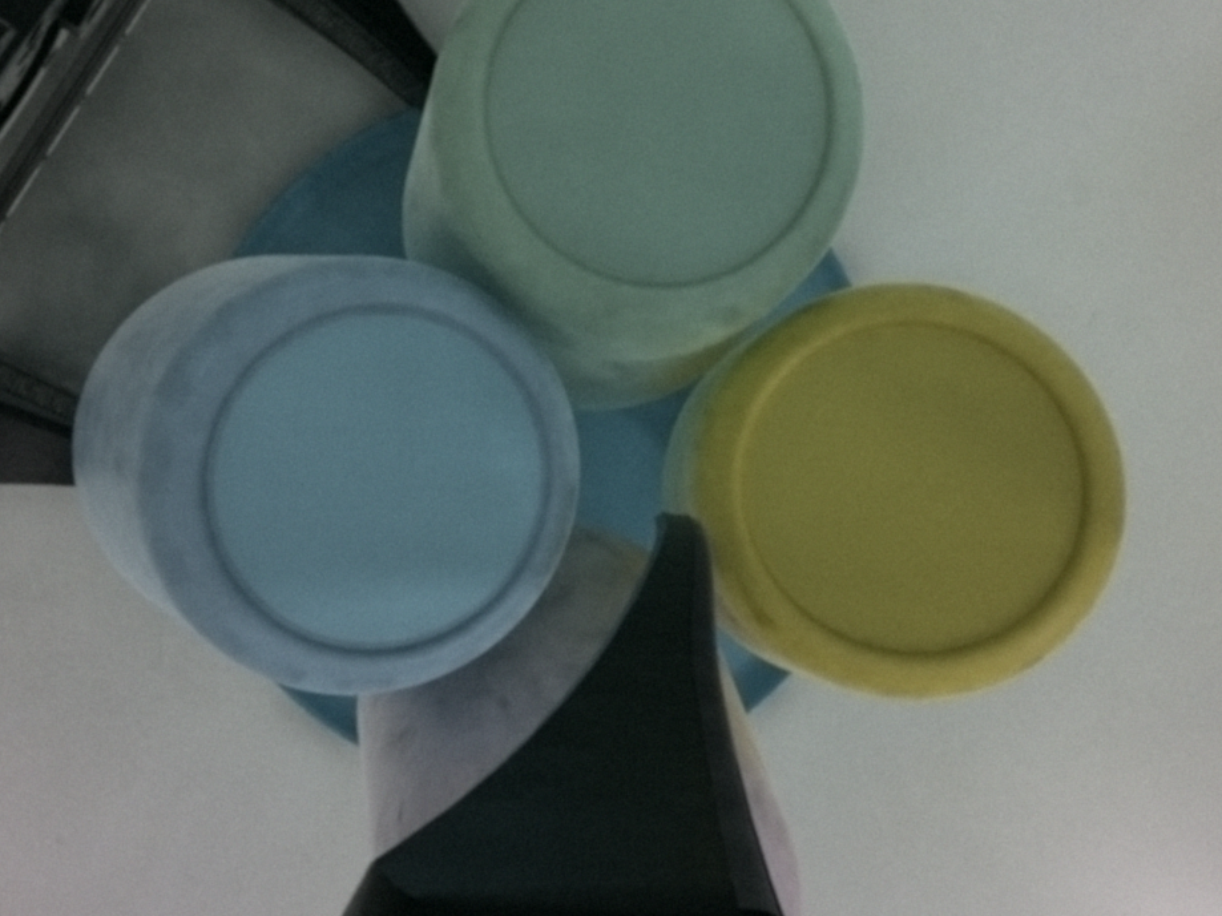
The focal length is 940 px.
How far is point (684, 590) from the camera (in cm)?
8.8
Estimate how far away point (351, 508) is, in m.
0.112
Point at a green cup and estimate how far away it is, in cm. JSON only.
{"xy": [595, 105], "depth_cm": 11.6}
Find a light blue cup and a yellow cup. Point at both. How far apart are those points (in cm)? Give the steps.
Light blue cup: pixel (404, 488), depth: about 11.5 cm
Yellow cup: pixel (833, 480), depth: about 12.7 cm
Difference across the image: about 5.5 cm
Depth difference = 12.7 - 11.5 = 1.2 cm
Total distance = sqrt(difference across the image^2 + depth difference^2) = sqrt(5.5^2 + 1.2^2) = 5.6 cm
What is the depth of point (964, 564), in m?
0.123
